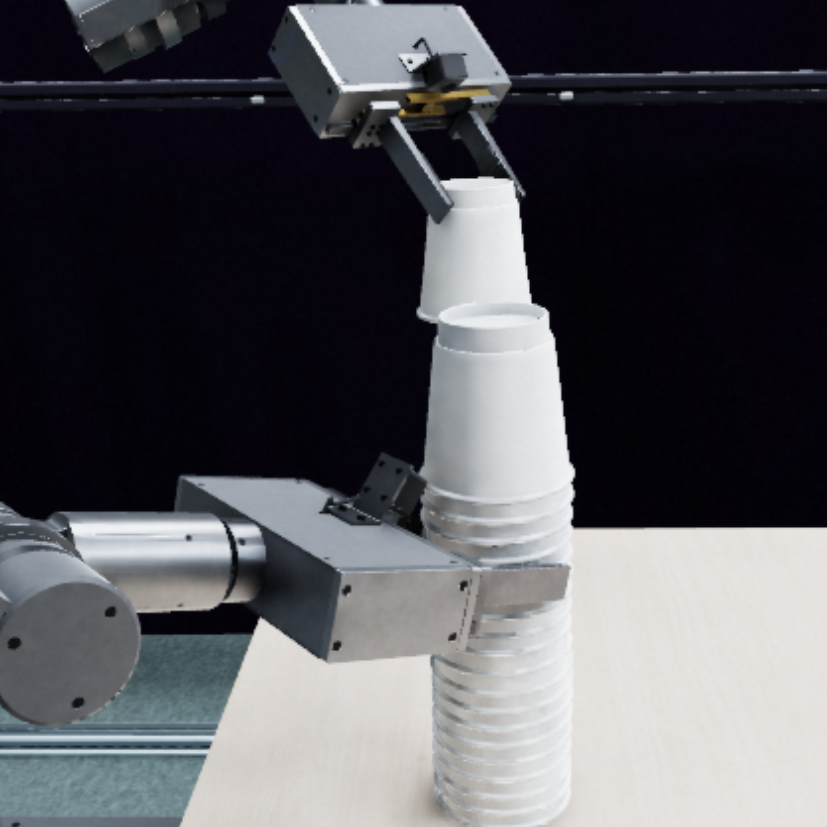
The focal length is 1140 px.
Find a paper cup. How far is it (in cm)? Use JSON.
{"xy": [490, 357], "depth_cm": 59.1}
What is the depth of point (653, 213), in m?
1.909
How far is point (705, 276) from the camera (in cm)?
190.6
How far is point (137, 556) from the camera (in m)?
0.509
